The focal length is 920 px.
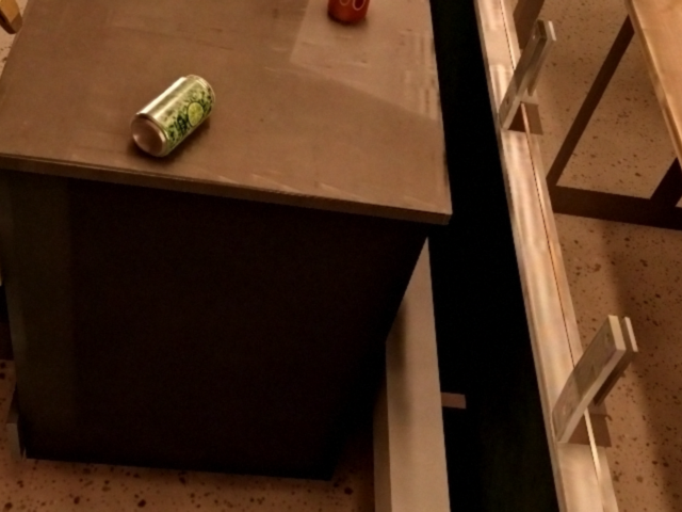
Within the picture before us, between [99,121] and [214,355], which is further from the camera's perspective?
[214,355]

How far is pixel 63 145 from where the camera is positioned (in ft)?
3.947

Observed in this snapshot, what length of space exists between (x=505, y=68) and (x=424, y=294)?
0.445 metres

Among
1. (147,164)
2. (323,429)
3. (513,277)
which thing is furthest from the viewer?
(323,429)

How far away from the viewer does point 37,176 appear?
1203mm

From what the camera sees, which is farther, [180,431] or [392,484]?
[180,431]

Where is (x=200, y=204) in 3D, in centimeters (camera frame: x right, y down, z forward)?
(-19.0, -7.0, 124.7)

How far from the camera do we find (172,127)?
3.894ft

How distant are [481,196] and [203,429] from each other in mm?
669

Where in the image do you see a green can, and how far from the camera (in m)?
[194, 102], 1.221 m

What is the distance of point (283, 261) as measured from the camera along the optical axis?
1341 mm

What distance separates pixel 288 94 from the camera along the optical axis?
136.0 cm

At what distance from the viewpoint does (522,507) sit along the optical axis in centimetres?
129.9

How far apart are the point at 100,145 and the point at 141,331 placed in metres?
0.363

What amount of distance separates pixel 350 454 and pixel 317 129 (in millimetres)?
895

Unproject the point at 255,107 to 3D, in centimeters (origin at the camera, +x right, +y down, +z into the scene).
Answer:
(-12.4, -21.5, 132.7)

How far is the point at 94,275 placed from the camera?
1.357 metres

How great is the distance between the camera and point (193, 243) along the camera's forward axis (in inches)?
51.47
